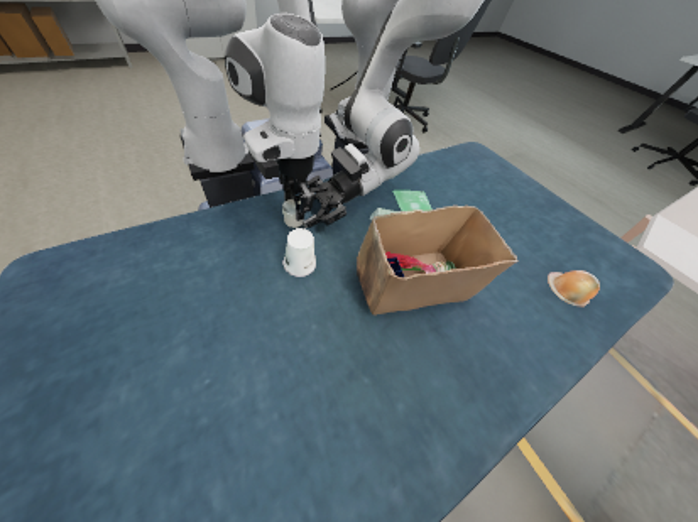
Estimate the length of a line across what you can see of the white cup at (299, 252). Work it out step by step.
Real size ≈ 10.6 cm
Endpoints: (299, 228), (299, 277)
Apparent size = 277 - 228 = 49 px
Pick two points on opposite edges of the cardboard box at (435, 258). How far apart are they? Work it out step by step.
Real size ≈ 19.4 cm
Endpoints: (427, 211), (443, 303)
Apparent size = sqrt((443 - 427)^2 + (303 - 211)^2) = 93 px
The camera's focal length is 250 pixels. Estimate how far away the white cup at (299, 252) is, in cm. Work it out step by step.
Depth = focal length * real size / apparent size = 250 * 10.6 / 49 = 54.1 cm
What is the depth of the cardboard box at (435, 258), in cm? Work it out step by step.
Depth = focal length * real size / apparent size = 250 * 19.4 / 93 = 52.2 cm
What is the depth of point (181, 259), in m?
0.548
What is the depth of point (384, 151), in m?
0.547
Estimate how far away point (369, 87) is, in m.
0.549
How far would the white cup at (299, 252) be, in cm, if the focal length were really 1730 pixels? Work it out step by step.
Depth = focal length * real size / apparent size = 1730 * 10.6 / 49 = 374.2 cm
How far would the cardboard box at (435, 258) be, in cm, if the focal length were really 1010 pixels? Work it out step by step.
Depth = focal length * real size / apparent size = 1010 * 19.4 / 93 = 210.7 cm
